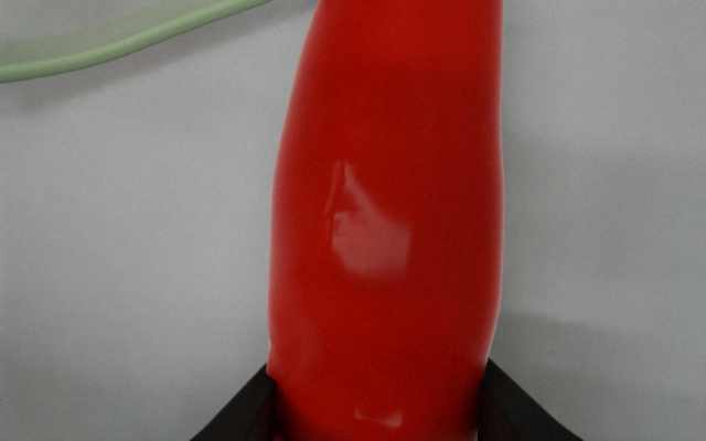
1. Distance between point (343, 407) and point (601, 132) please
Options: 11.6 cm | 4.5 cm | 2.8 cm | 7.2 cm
11.6 cm
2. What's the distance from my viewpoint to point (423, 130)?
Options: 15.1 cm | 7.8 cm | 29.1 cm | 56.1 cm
7.8 cm
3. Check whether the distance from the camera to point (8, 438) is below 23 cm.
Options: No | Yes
Yes
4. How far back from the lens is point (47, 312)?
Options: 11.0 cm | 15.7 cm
15.7 cm
